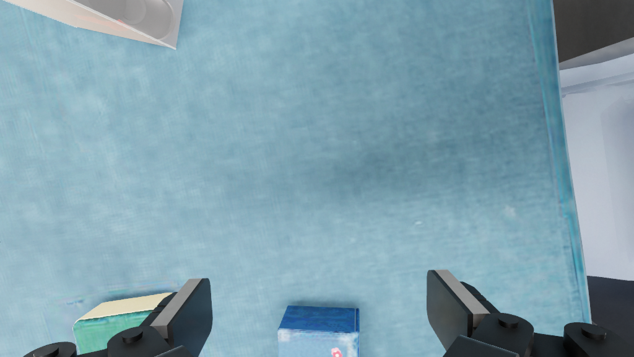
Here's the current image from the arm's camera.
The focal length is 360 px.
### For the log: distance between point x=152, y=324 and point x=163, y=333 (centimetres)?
0.4 centimeters.

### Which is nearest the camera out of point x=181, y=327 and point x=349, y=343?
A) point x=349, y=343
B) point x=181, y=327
B) point x=181, y=327

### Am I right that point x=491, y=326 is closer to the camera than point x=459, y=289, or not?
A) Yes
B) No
A) Yes

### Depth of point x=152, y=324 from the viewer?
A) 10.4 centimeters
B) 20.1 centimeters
A) 10.4 centimeters

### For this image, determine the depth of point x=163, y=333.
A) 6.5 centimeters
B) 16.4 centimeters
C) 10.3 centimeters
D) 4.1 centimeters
C) 10.3 centimeters

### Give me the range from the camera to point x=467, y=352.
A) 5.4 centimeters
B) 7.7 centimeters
B) 7.7 centimeters

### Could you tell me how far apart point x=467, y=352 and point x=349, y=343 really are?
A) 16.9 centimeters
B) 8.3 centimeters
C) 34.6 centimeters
A) 16.9 centimeters

